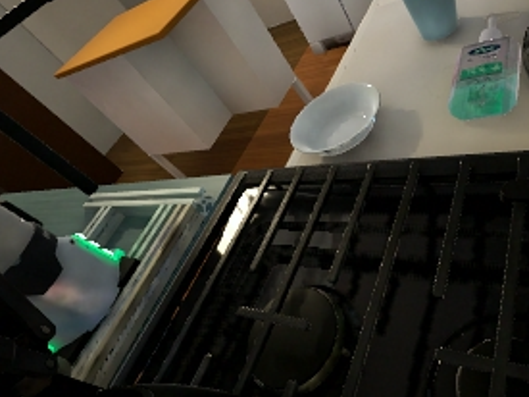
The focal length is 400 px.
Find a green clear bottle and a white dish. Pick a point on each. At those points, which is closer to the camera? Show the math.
Green clear bottle: at (479, 79), depth: about 44.6 cm
White dish: at (337, 116), depth: about 59.6 cm
Depths: 44.6 < 59.6
Closer to the camera: green clear bottle
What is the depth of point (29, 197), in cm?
123.1
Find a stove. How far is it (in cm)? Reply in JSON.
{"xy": [456, 170], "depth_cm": 39.0}
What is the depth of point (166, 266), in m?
0.65
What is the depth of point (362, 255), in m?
0.44
